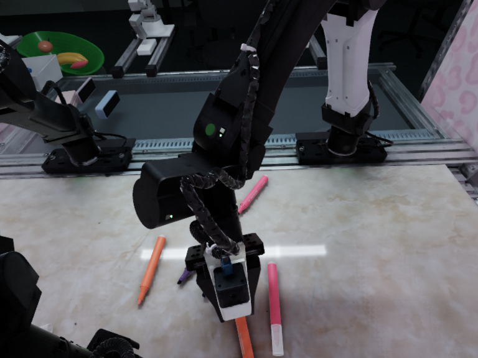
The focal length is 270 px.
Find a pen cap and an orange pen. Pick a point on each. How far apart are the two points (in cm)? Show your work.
Pen cap: pixel (277, 337), depth ≈ 37.4 cm
Orange pen: pixel (160, 244), depth ≈ 48.4 cm
Offset across the image ≈ 22.1 cm
Depth offset = 48.4 - 37.4 = 11.0 cm
Distance = √(offset across the image² + depth offset²) = √(22.1² + 11.0²) = 24.7 cm
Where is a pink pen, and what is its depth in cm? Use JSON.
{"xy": [261, 181], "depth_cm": 57.9}
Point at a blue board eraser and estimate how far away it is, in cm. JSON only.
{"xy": [107, 105], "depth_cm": 78.9}
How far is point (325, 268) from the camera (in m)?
0.456
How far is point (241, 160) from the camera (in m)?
0.293
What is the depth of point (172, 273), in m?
0.460
